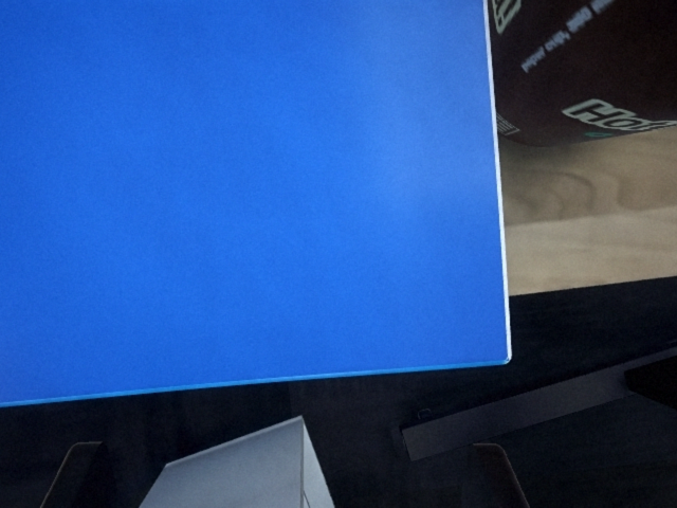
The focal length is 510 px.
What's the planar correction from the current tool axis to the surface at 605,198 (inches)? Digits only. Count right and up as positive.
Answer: 4, 2
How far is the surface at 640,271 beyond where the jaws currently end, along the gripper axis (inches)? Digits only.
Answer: 2
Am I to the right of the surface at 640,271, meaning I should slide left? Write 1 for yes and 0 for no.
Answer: 0
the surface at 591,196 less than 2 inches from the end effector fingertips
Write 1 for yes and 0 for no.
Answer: 0
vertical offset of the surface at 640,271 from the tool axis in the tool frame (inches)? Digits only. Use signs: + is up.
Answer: 1
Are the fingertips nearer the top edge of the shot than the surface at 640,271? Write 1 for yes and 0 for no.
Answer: 0
